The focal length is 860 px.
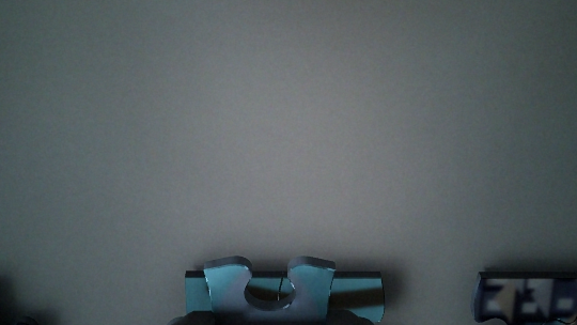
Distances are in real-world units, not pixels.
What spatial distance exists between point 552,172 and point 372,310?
34 mm

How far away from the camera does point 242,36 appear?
11.8cm

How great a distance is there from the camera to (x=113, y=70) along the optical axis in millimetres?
119

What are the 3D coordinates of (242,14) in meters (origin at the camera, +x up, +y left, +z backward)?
(0.020, 0.006, -0.116)

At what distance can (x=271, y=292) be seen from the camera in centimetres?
12.9

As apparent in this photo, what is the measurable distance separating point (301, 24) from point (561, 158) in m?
0.043

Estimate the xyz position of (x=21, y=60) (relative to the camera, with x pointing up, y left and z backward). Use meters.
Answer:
(0.014, 0.037, -0.119)

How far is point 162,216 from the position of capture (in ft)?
0.419

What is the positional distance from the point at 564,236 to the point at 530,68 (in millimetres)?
27

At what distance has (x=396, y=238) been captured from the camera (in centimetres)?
12.9

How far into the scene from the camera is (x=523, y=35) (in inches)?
4.63

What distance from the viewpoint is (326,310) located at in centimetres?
9.7

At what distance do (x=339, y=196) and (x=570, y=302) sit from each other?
3.9cm

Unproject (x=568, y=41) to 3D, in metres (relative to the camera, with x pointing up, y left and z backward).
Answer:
(0.017, -0.038, -0.118)

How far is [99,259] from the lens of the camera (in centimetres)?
13.0

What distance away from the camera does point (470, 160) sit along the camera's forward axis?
0.124 metres

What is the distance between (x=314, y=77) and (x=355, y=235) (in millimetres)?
25

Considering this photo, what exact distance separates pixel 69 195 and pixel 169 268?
0.019m
